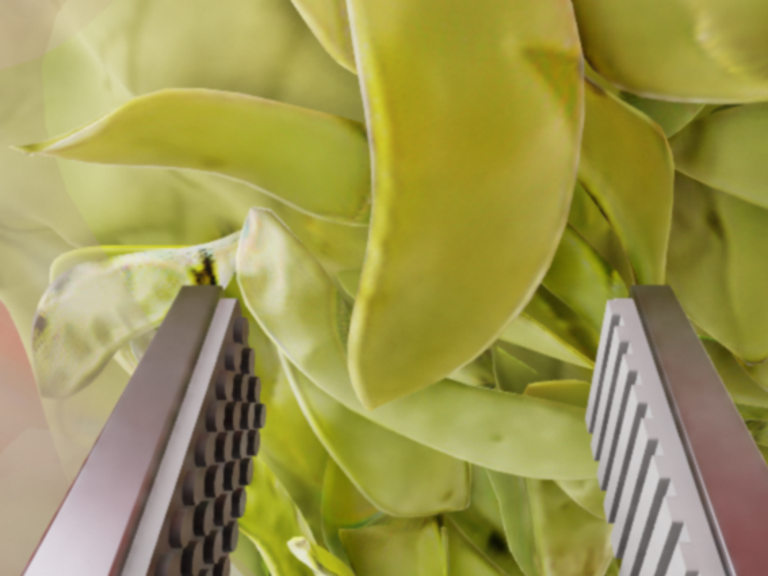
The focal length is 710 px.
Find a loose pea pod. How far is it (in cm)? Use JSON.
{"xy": [465, 58], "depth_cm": 8.7}
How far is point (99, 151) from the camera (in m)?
0.091
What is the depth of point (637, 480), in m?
0.071
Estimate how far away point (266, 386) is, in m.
0.148
